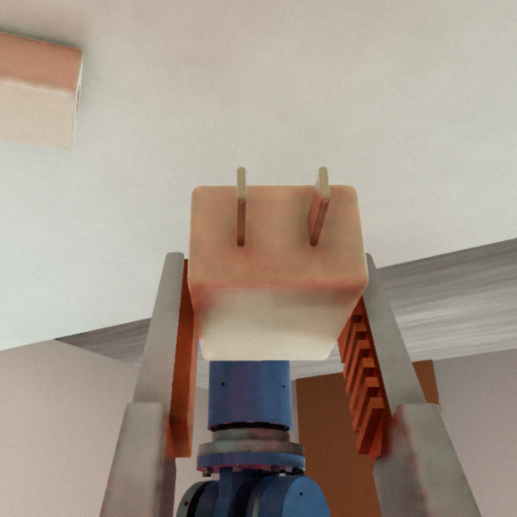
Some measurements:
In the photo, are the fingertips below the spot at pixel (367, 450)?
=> No.
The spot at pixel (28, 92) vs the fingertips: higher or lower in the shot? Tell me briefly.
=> In the shot, the spot at pixel (28, 92) appears higher than the fingertips.
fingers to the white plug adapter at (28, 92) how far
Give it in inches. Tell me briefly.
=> The fingertips are 4.3 in from the white plug adapter at (28, 92).
